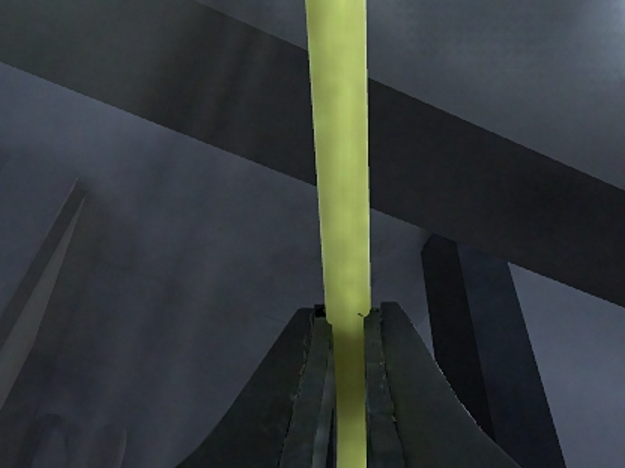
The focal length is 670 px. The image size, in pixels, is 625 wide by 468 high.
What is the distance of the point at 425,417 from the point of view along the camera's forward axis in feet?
0.209

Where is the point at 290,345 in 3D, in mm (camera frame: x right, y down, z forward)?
(-3, 13, 84)

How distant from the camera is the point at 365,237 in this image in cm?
8.2

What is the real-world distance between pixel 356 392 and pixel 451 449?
0.040 meters

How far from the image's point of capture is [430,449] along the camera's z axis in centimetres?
5.9

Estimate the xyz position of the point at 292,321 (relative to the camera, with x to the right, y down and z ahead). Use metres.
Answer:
(-0.003, 0.012, 0.092)

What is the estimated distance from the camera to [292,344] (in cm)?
8.5

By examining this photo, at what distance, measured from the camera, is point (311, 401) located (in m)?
0.070

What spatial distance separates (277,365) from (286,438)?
0.017m

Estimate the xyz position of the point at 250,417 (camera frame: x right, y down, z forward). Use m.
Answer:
(-0.006, 0.017, 0.067)

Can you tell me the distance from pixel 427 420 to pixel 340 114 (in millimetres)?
31

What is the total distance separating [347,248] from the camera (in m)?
0.081

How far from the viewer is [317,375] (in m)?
0.076

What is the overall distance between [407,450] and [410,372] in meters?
0.016

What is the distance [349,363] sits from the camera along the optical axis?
0.094 m

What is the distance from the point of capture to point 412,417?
2.51 inches
